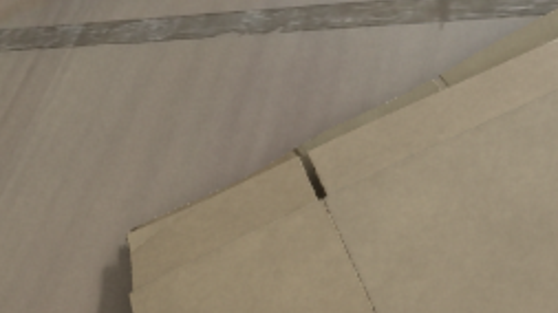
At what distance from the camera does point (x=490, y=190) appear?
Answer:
approximately 43.2 cm
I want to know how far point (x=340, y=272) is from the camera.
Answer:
approximately 43.2 cm
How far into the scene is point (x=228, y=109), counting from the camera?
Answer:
approximately 58.2 cm
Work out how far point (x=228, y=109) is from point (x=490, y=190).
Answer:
approximately 20.6 cm
